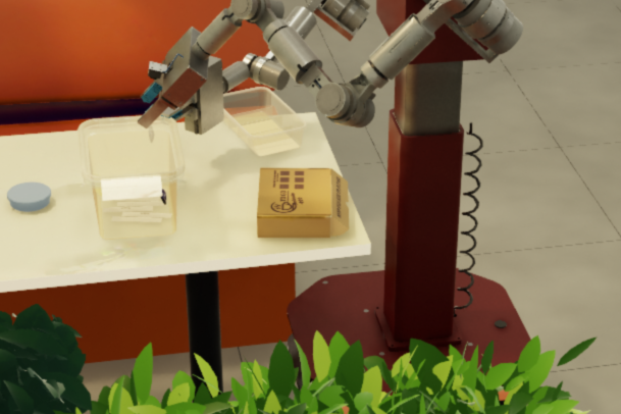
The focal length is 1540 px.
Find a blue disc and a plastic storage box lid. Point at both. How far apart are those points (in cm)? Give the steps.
Blue disc: at (31, 196), depth ≈ 312.3 cm
Plastic storage box lid: at (132, 142), depth ≈ 307.0 cm
Gap across the image ≈ 23.9 cm
Depth gap = 312.3 − 307.0 = 5.3 cm
Total distance = √(gap across the image² + depth gap²) = √(23.9² + 5.3²) = 24.5 cm
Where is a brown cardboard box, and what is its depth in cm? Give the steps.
Position in the image: (279, 190)
Opposite edges: (258, 202), (345, 202)
Apparent size = 345 − 258 = 87 px
Real size ≈ 18.1 cm
Distance from the camera = focal length × real size ÷ apparent size = 1540 × 18.1 ÷ 87 = 320.4 cm
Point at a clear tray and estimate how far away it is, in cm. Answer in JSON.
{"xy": [279, 121], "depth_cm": 345.3}
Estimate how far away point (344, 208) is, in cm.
312.0
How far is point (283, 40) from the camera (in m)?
2.803
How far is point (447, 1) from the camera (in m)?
2.715
